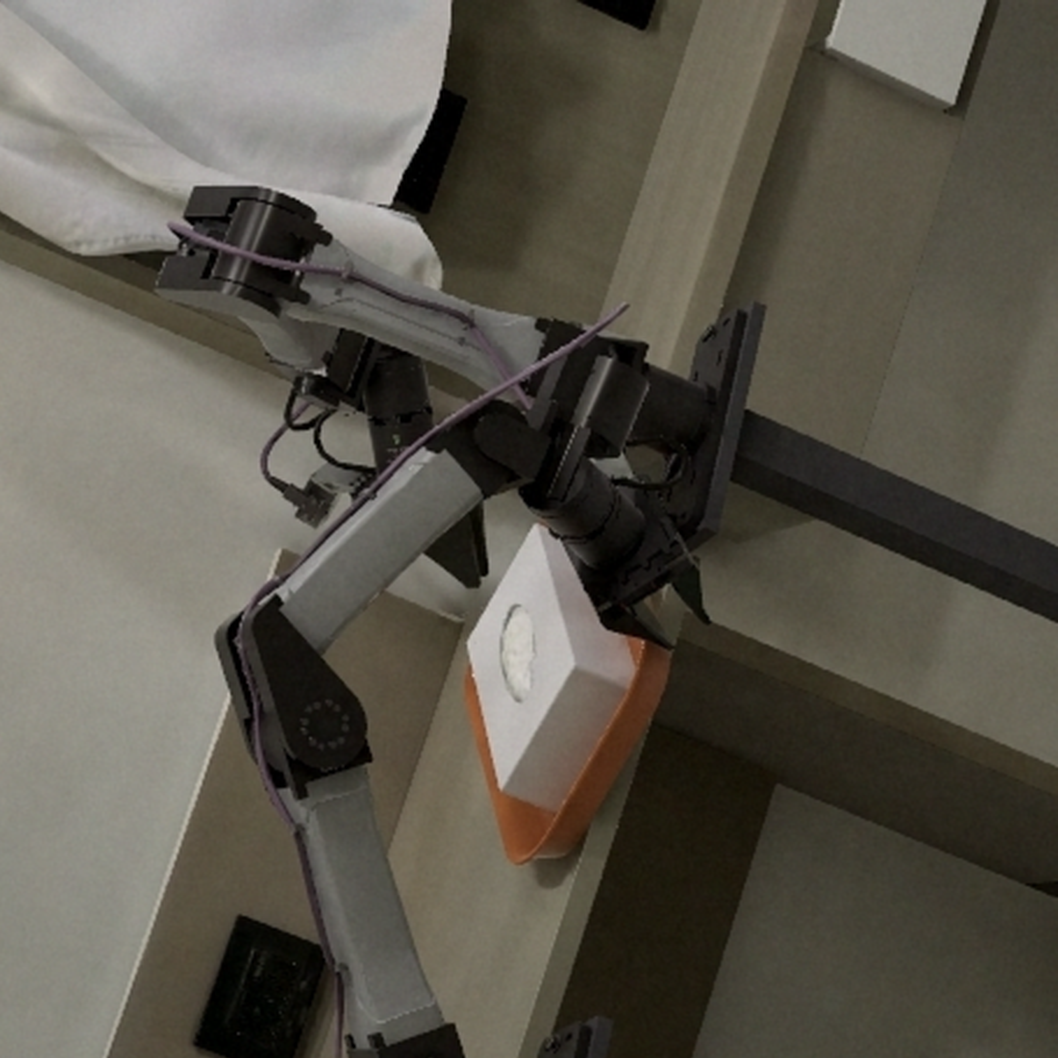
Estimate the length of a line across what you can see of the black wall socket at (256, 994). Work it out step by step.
True size ≈ 9.1 cm
Opposite edges: (214, 980), (308, 1012)
Size in the image = sqrt((308 - 214)^2 + (1012 - 980)^2) = 99 px
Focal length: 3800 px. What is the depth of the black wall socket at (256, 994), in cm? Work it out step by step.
Depth = focal length * true size / size in the image = 3800 * 9.1 / 99 = 349.3 cm
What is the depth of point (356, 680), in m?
3.418
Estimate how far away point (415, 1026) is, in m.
2.687
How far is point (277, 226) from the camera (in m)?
2.949
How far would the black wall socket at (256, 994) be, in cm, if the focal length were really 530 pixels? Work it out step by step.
Depth = focal length * true size / size in the image = 530 * 9.1 / 99 = 48.7 cm
